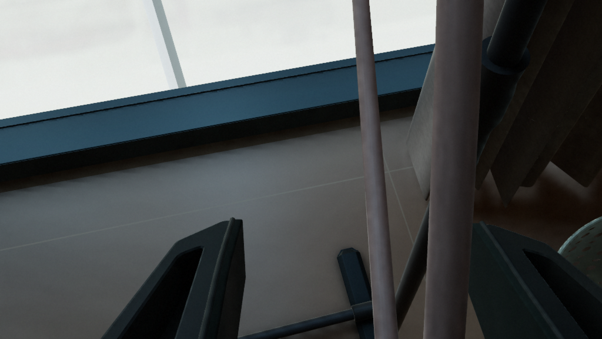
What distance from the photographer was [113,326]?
0.208ft

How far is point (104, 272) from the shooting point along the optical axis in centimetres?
105.3

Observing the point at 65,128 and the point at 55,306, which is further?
the point at 65,128

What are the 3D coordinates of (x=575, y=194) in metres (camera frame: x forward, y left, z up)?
(1.121, -0.508, -0.046)

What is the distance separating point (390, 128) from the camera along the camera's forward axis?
1.197 metres

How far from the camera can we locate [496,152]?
992 millimetres

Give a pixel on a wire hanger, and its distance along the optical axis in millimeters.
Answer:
(461,52), 47 millimeters

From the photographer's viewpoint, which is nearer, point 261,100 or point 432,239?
point 432,239

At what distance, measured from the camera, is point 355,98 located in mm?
1157

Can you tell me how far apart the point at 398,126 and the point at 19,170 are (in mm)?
722

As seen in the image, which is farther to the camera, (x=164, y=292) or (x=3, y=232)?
(x=3, y=232)

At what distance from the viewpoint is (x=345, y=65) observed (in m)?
1.198

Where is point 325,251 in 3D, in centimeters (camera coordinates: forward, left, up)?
(106.9, -4.4, -14.5)

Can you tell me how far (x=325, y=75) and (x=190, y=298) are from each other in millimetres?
1135

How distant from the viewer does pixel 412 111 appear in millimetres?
1214

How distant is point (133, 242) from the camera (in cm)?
108.1

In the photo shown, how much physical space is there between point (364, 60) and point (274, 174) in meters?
1.030

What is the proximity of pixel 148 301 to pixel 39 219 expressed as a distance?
113.7 cm
